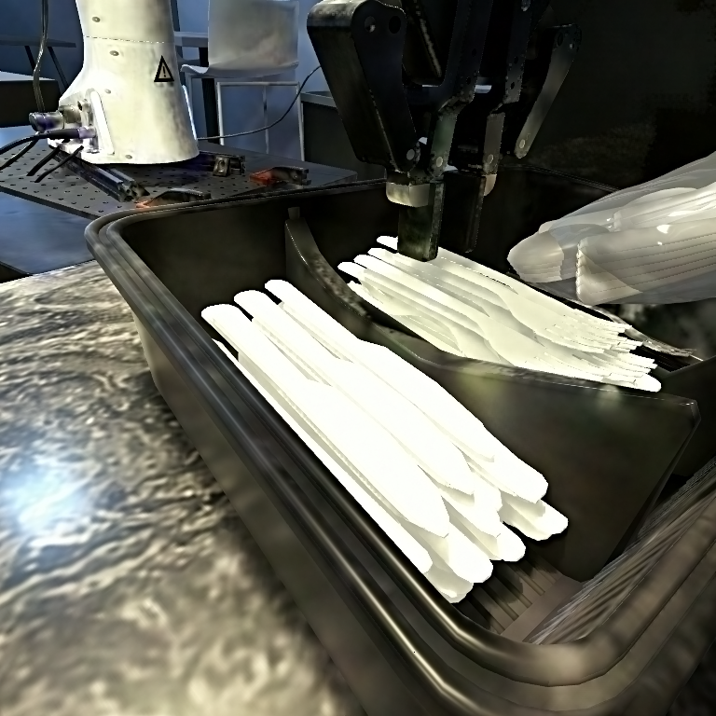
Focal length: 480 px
**Question:** The point at (119, 519) and the point at (130, 424): how much farther off is the second one, in cm? Roughly is fine.
**Answer:** The distance from the camera to the point at (130, 424) exceeds that to the point at (119, 519) by 4 cm.

**Question:** The disposable fork located at (526, 354) and the point at (93, 302): how much farther off is the second one, in cm? Roughly is fine.
**Answer:** The distance from the camera to the point at (93, 302) exceeds that to the disposable fork located at (526, 354) by 11 cm.

**Question:** The point at (406, 454) and the point at (435, 309): how much farther off is the second one, in cm? Roughly is fine.
**Answer:** The distance from the camera to the point at (435, 309) exceeds that to the point at (406, 454) by 7 cm.

**Question:** Is the point at (435, 284) less than 20 cm away from where the picture was taken? Yes or no?
**Answer:** no

